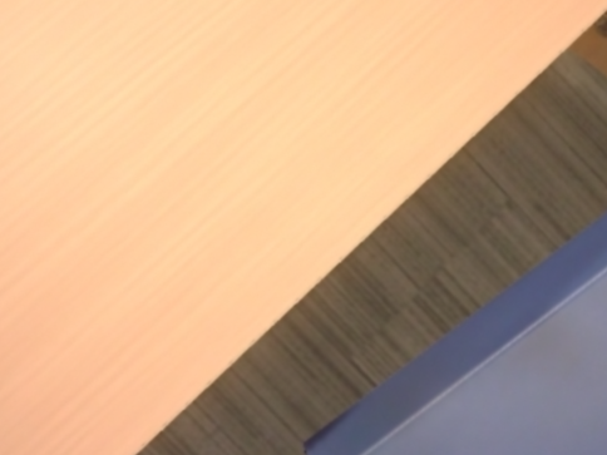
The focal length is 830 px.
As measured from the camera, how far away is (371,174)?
0.288m

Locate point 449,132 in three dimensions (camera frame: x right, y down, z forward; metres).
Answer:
(0.051, -0.034, 0.291)

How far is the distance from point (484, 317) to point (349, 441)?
0.261ft

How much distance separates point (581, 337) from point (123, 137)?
199 mm

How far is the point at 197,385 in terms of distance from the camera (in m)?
0.275

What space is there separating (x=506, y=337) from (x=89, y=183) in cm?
17.4

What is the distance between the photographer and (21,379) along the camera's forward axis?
27.2cm

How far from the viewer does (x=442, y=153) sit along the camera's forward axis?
0.951ft

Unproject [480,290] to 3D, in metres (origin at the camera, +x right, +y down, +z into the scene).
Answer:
(0.256, 0.090, 1.183)

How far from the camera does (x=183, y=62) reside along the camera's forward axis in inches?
11.40

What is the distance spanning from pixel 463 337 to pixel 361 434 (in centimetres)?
6.0

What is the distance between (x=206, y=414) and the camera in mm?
1139

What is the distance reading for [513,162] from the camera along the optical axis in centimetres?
121.2

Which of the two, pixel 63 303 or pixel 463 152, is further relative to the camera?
pixel 463 152

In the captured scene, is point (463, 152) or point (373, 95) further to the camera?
point (463, 152)

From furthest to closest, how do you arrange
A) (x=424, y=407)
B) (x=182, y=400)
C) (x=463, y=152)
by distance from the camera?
(x=463, y=152), (x=424, y=407), (x=182, y=400)

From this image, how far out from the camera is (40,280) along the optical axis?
0.908 feet

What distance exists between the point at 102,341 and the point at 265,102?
9.6 centimetres

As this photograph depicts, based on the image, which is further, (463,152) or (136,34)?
(463,152)

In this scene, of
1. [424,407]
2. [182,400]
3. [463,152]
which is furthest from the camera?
[463,152]

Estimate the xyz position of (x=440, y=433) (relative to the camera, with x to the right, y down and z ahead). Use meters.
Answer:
(0.056, 0.085, 0.337)

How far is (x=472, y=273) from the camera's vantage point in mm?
1186

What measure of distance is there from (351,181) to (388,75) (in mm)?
40
